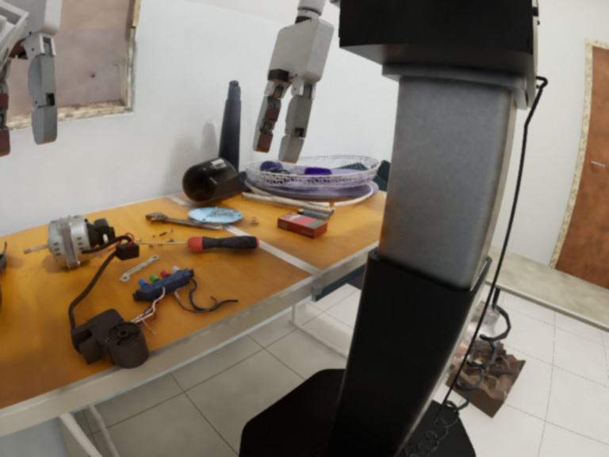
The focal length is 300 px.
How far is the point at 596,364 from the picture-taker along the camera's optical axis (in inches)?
36.96

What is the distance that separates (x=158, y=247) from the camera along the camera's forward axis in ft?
1.66

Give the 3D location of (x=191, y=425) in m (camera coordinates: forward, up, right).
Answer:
(0.805, -0.664, -0.381)

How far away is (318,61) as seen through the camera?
494 mm

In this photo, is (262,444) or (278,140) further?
(278,140)

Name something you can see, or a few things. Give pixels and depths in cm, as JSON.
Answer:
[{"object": "light blue round plate", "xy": [201, 213], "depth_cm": 67.2}, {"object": "silver fan motor", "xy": [65, 252], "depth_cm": 37.4}, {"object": "long screwdriver", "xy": [201, 240], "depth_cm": 49.2}, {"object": "white fan guard", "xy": [336, 181], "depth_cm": 99.1}, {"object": "control panel", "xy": [179, 276], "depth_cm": 39.3}, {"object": "black switch box", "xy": [131, 343], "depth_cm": 24.1}]

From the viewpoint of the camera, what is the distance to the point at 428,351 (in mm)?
317

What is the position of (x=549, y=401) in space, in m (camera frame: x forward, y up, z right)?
(0.830, -0.747, 1.059)

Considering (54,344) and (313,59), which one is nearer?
(54,344)

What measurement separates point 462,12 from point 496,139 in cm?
12.3

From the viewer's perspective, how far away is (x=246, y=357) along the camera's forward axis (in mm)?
1153

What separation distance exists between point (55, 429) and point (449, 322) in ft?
3.74

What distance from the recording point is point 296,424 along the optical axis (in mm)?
627

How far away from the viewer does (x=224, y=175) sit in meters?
0.75

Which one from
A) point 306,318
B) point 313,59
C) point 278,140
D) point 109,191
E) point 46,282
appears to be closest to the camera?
point 46,282

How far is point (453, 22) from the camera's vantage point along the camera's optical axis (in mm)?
162

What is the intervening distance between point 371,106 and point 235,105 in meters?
0.94

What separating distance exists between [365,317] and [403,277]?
0.282ft
